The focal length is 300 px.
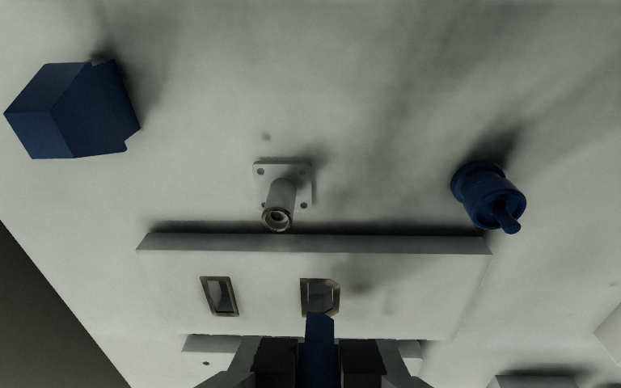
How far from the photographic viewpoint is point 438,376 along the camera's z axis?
0.517 ft

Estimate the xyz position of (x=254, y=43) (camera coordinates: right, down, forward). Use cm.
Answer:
(-1.3, -3.6, 7.0)

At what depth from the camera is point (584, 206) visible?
3.67 inches

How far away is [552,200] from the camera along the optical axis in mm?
92

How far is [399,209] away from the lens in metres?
0.097

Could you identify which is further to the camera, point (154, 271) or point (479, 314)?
point (479, 314)

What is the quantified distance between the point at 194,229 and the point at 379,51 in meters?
0.081

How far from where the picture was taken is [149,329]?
142 millimetres

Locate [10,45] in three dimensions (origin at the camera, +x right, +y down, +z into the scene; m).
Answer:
(-0.073, -0.036, 0.073)

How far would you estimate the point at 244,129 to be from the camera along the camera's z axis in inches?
3.26

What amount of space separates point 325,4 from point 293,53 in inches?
0.48

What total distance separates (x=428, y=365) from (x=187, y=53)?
0.170 metres

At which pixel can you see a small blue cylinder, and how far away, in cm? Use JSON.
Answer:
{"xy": [484, 208], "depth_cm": 7.8}

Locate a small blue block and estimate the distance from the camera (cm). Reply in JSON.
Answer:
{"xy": [77, 109], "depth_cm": 6.0}

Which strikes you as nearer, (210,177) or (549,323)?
(210,177)

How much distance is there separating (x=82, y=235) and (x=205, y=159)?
0.061 meters

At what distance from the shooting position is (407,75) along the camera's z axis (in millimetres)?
73

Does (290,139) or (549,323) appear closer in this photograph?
(290,139)

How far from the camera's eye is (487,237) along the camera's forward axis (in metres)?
0.102
